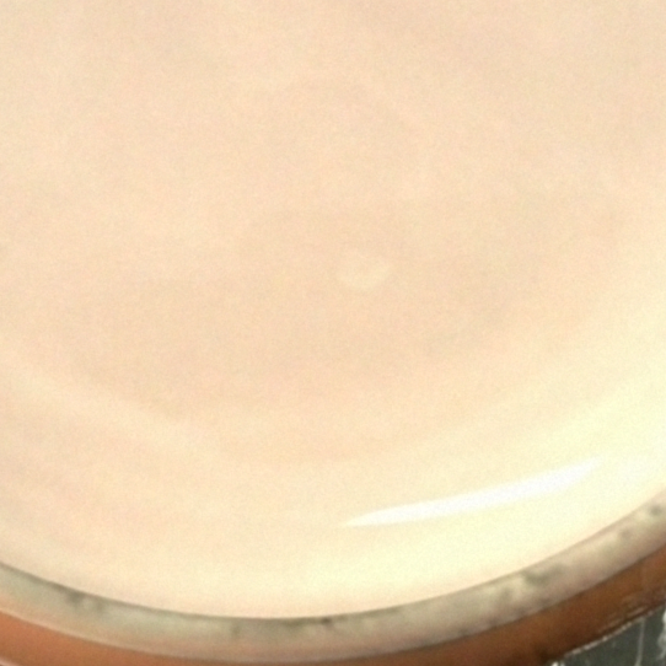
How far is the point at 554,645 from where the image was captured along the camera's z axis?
0.07 meters

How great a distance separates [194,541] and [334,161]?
2.1cm

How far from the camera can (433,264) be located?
7.0cm

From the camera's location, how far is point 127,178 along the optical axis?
7.1 centimetres

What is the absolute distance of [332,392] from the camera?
0.07 meters

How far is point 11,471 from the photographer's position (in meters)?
0.07

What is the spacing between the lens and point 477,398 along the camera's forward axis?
2.75 inches

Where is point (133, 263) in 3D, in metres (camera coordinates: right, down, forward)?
(-0.011, -0.004, 0.071)

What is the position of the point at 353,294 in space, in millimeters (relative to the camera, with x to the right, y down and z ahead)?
(1, -2, 71)

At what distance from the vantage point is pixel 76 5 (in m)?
0.07

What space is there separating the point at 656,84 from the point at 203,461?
0.103 ft

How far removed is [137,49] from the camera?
2.80 inches

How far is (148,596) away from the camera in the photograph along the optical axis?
0.07 m

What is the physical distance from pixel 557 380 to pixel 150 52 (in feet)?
0.09

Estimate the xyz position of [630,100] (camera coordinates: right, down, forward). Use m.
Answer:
(0.016, -0.012, 0.070)
